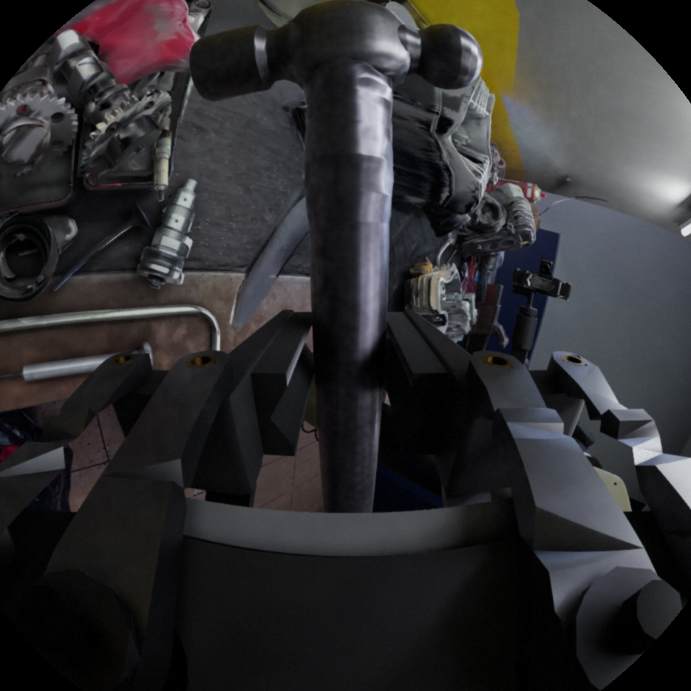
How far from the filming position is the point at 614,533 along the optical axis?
1.3 centimetres

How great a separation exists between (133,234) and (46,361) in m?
0.124

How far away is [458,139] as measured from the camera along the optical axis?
235 millimetres

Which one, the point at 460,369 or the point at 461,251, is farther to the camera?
the point at 461,251

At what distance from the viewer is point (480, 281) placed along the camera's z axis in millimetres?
890

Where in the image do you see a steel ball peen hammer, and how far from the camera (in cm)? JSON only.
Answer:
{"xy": [349, 349], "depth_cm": 8.4}

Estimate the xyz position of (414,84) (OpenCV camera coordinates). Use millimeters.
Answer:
(66, -245, 195)

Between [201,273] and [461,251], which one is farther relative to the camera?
[461,251]

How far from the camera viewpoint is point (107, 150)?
0.101m

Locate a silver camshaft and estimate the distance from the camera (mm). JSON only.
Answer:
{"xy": [163, 253], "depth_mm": 181}

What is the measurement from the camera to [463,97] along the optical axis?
7.30 inches

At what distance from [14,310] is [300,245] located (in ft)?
0.967

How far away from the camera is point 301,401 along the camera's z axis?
0.081 metres

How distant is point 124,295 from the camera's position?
18.9 centimetres

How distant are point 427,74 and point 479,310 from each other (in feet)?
3.427

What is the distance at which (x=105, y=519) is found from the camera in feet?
0.052

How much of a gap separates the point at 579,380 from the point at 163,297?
0.270 metres

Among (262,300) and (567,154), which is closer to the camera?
(262,300)

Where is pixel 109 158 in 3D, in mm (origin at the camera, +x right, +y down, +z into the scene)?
(-136, -110, 107)
